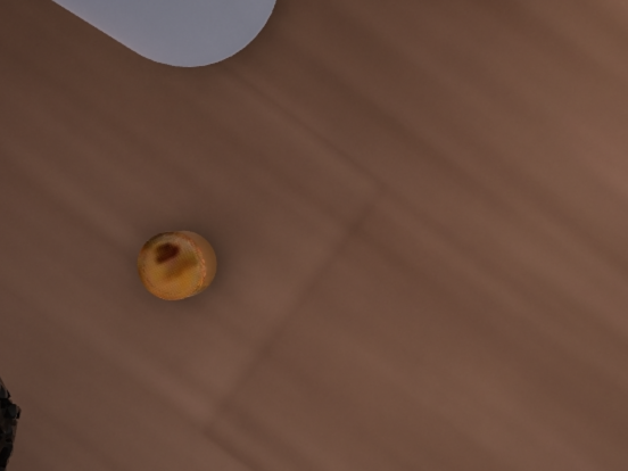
Question: Determine whether the gripper is lined up with the spot at [192, 46] to a tolerance of 4.9 centimeters.
Answer: no

Question: Distance of the spot at [213, 60] from the gripper fingertips? In cm, please. A rough figure will do. Digits only.
Answer: 29

Question: Tell the distance of the fingers tips to the spot at [184, 14]. In cm, please. A rough figure will do. Digits only.
Answer: 24

